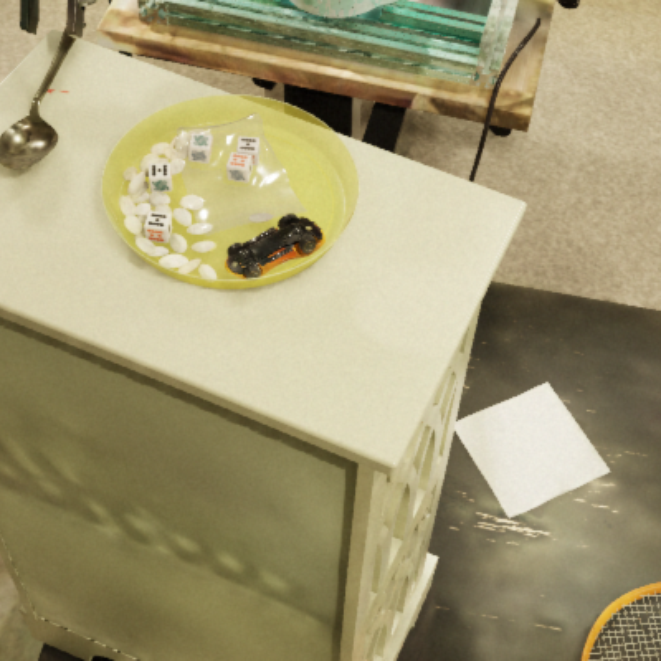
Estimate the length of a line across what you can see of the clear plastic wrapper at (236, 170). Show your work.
Real size: about 7.1 cm
Endpoints: (185, 183), (278, 161)
Size in the image = sqrt((278 - 185)^2 + (183 - 161)^2) = 96 px
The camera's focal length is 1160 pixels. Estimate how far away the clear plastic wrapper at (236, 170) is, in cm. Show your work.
Distance = focal length * real size / size in the image = 1160 * 7.1 / 96 = 85.8 cm
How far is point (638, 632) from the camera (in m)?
1.492
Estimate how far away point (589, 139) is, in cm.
259.4
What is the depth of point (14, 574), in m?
1.238
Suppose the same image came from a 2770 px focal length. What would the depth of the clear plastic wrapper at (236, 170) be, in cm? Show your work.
Distance = focal length * real size / size in the image = 2770 * 7.1 / 96 = 204.9 cm
